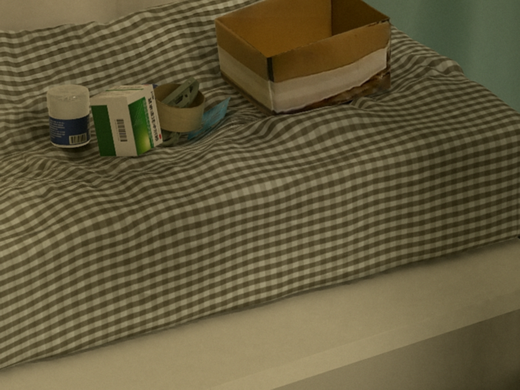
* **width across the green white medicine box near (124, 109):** 10 centimetres.
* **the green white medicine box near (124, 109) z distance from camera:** 302 centimetres.
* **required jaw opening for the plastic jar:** 6 centimetres.
